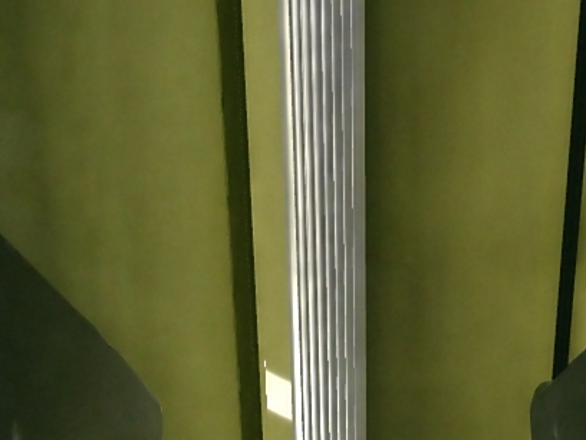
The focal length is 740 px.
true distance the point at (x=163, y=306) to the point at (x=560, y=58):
82mm.
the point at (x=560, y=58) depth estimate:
128mm.
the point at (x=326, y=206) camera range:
112mm.
